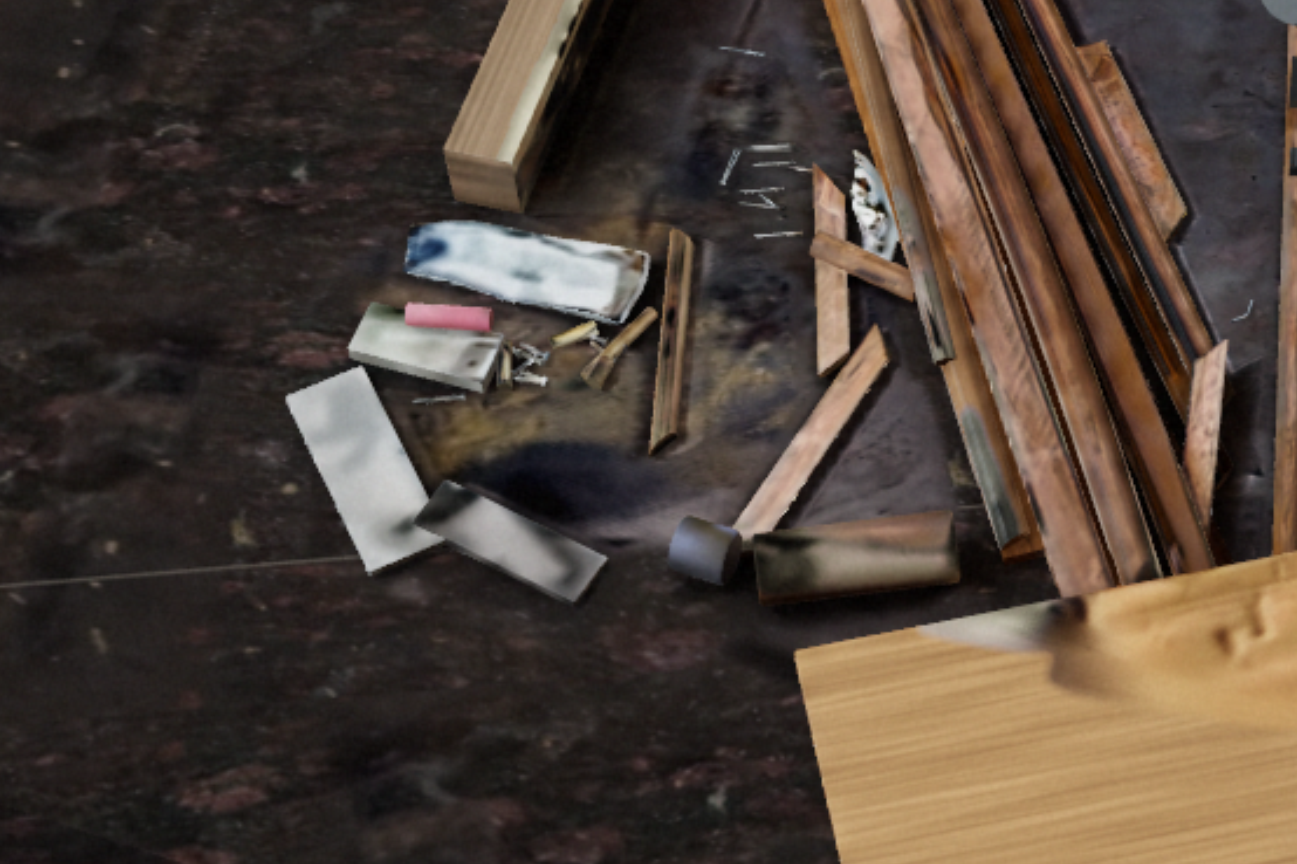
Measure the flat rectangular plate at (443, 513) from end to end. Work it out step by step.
Physical size: about 11.1 cm
Edge pixels: (428, 503), (592, 582)
Size in the image = sqrt((592 - 428)^2 + (582 - 503)^2) = 182 px
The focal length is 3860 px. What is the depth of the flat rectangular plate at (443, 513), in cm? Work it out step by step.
Distance from the camera = focal length * physical size / size in the image = 3860 * 11.1 / 182 = 235.4 cm
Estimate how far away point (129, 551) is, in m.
2.249
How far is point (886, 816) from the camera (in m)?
2.039
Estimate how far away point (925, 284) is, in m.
2.300
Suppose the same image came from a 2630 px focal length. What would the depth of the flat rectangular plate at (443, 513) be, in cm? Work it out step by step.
Distance from the camera = focal length * physical size / size in the image = 2630 * 11.1 / 182 = 160.4 cm
